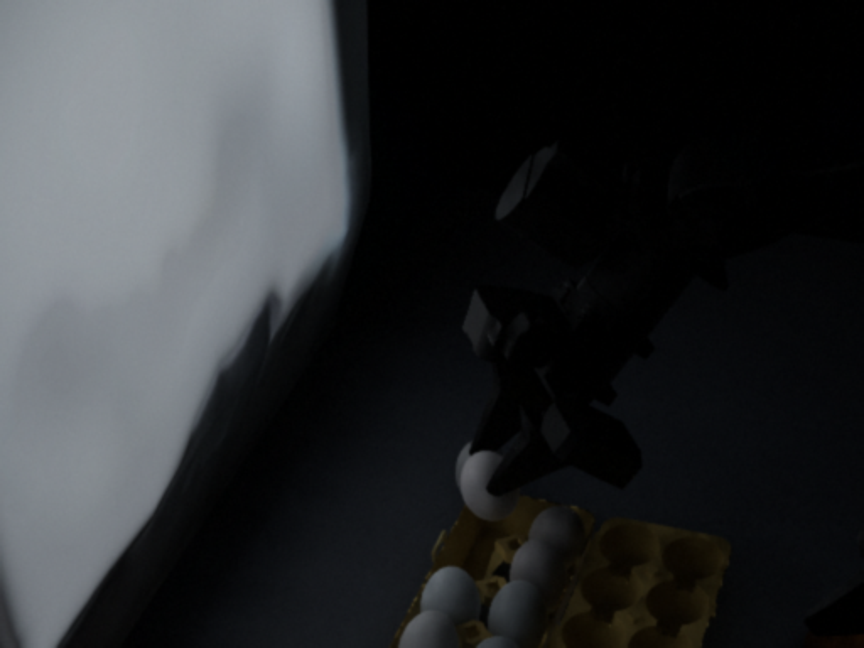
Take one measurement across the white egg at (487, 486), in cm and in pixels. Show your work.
Real size: about 5.0 cm
Edge pixels: (471, 455), (504, 517)
Size in pixels = sqrt((504 - 471)^2 + (517 - 455)^2) = 70 px
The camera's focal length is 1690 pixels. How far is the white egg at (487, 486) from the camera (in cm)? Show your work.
Distance from the camera = focal length * real size / size in pixels = 1690 * 5.0 / 70 = 120.7 cm
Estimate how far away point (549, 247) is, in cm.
108.0
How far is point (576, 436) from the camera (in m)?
1.047
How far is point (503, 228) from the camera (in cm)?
155.5
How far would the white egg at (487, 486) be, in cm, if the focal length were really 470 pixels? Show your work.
Distance from the camera = focal length * real size / size in pixels = 470 * 5.0 / 70 = 33.6 cm
